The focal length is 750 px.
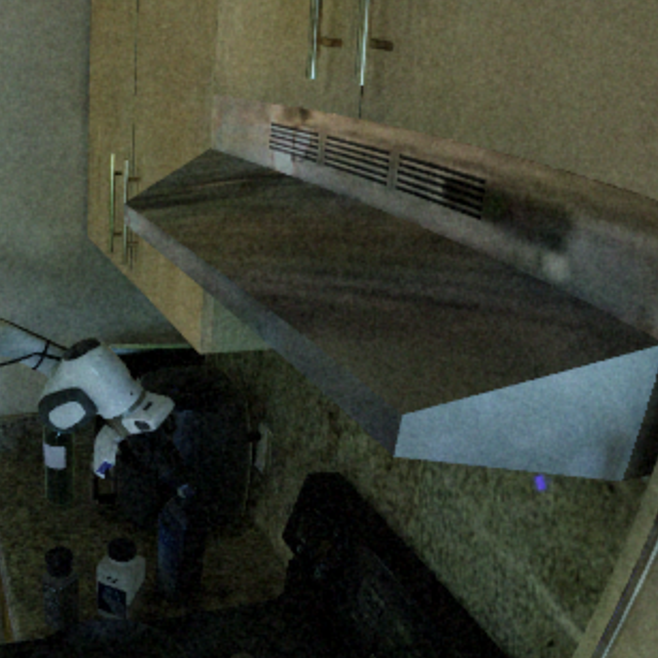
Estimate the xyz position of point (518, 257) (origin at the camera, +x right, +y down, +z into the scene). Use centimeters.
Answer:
(14.0, -5.4, 54.3)

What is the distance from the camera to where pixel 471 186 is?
58.2 cm

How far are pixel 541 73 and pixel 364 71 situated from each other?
7.40 inches

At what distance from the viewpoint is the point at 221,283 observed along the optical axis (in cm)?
67.0

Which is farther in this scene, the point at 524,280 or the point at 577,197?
the point at 524,280

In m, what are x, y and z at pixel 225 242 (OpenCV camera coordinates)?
(-0.099, -0.085, 0.727)

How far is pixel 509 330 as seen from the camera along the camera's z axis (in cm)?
48.1

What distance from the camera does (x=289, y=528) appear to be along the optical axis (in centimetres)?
135.3

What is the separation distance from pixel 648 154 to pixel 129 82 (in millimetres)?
1173

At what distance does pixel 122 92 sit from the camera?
143.3 centimetres

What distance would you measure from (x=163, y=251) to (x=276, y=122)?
0.205 m

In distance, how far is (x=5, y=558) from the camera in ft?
4.781

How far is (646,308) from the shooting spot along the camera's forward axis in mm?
444

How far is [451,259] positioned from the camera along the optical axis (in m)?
0.579

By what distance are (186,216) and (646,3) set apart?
54.8 cm
